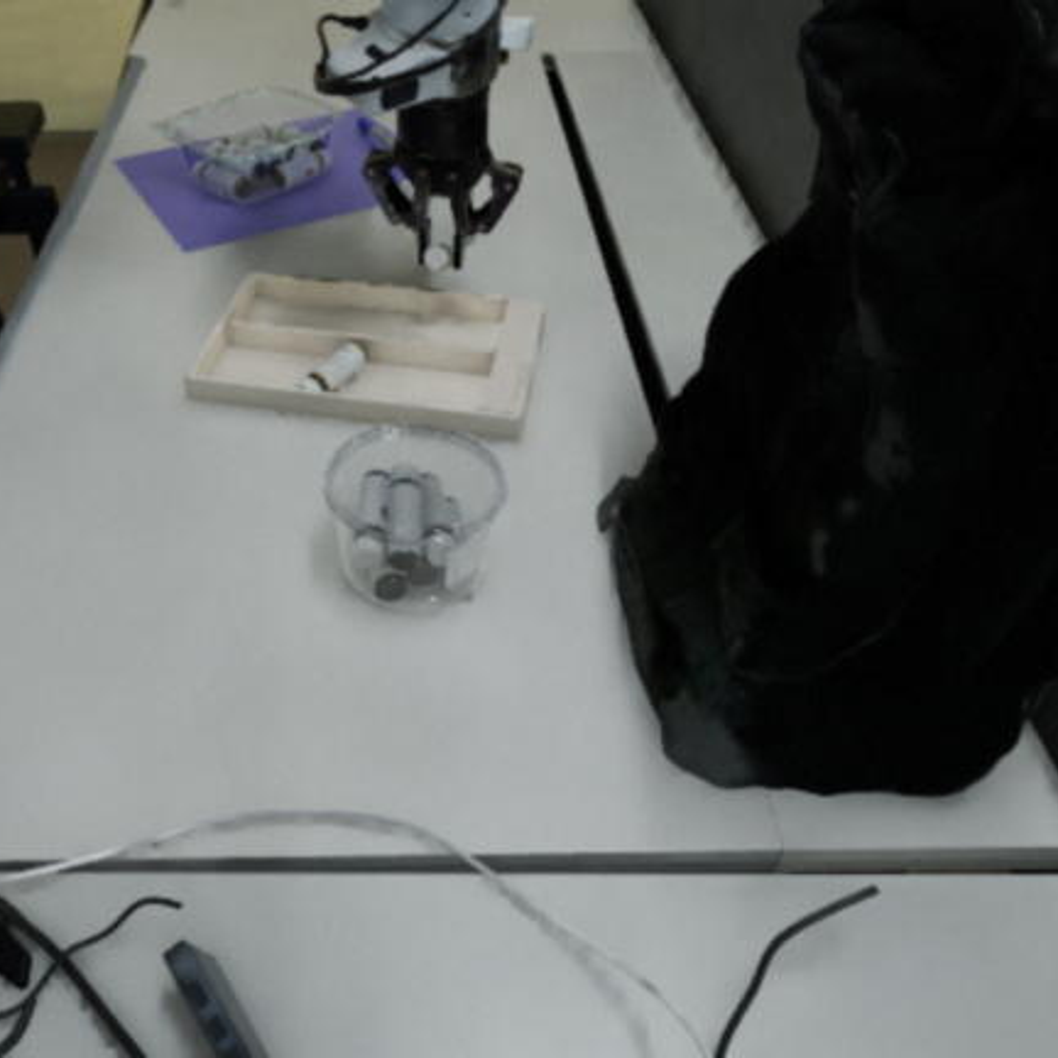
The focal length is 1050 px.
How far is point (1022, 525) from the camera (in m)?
0.489
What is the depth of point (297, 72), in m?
1.465
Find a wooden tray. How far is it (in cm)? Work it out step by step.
Pixel: (255, 356)
Edge pixels: (213, 332), (536, 371)
Apparent size = sqrt((536 - 213)^2 + (371 - 332)^2) = 325 px
Actual size ≈ 29.2 cm
Distance = focal length * actual size / apparent size = 1050 * 29.2 / 325 = 94.3 cm
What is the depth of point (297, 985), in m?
0.535
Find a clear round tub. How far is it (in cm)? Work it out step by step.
Pixel: (412, 581)
Edge pixels: (343, 562), (487, 567)
Apparent size = sqrt((487 - 343)^2 + (567 - 562)^2) = 144 px
Actual size ≈ 9.9 cm
Distance = focal length * actual size / apparent size = 1050 * 9.9 / 144 = 72.2 cm
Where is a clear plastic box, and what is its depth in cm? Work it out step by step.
Pixel: (214, 140)
Edge pixels: (186, 168), (342, 111)
Apparent size = sqrt((342 - 186)^2 + (168 - 111)^2) = 166 px
Actual size ≈ 18.8 cm
Distance = focal length * actual size / apparent size = 1050 * 18.8 / 166 = 118.9 cm
